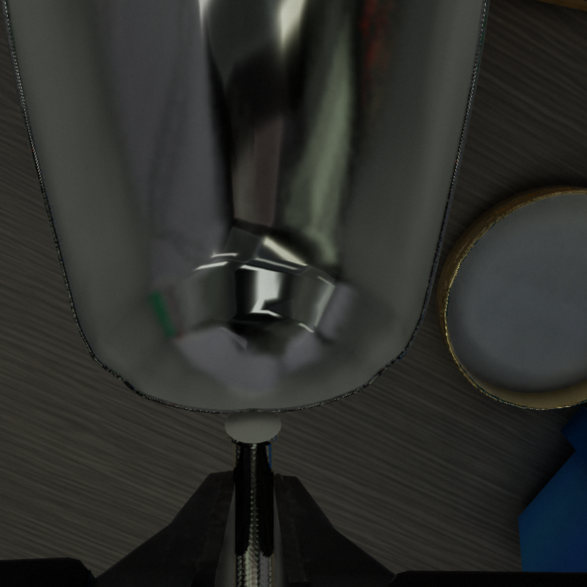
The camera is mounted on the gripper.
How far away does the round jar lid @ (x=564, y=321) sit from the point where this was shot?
24.6 cm
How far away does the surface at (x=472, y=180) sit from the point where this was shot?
23.1 cm
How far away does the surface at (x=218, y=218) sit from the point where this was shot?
12.1 cm
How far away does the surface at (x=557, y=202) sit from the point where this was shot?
23.2 cm
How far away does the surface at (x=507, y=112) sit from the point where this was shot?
22.4 cm
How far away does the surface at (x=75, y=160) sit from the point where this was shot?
9.4 cm
